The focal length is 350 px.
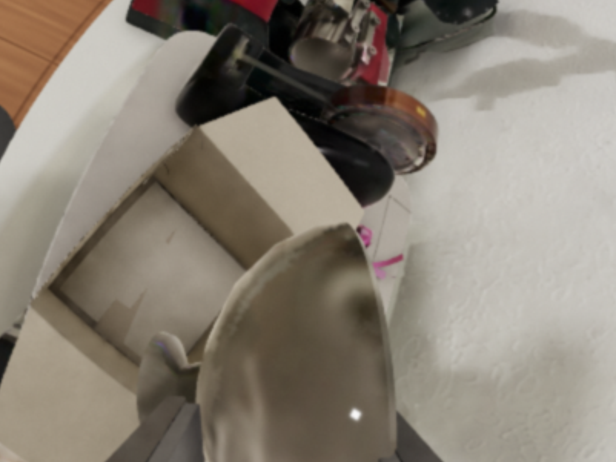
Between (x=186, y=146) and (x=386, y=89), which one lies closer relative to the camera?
(x=186, y=146)

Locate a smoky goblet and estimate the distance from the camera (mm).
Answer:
(268, 429), 51 mm

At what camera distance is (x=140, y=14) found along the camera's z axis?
35.8 centimetres

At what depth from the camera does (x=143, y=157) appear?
0.230 meters

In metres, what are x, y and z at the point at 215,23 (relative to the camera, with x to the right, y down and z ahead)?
(-0.106, -0.253, 0.367)

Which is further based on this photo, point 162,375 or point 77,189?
point 77,189

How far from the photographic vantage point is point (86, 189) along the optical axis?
8.04 inches

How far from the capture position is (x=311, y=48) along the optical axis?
494 millimetres

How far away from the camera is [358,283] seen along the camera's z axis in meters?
0.062

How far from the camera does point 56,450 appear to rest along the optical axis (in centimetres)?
9.5

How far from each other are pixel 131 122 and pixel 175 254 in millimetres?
103

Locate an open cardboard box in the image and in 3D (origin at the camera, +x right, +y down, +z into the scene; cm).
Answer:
(261,177), at (-2.3, -2.7, 17.5)

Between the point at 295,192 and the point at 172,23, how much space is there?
34.3 centimetres

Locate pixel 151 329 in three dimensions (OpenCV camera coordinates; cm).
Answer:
(-10.8, 6.8, 22.1)

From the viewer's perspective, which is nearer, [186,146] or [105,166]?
[186,146]

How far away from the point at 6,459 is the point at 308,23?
54.9 centimetres

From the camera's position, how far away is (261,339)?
0.198ft

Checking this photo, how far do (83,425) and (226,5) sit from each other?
0.403 metres

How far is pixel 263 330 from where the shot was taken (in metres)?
0.061
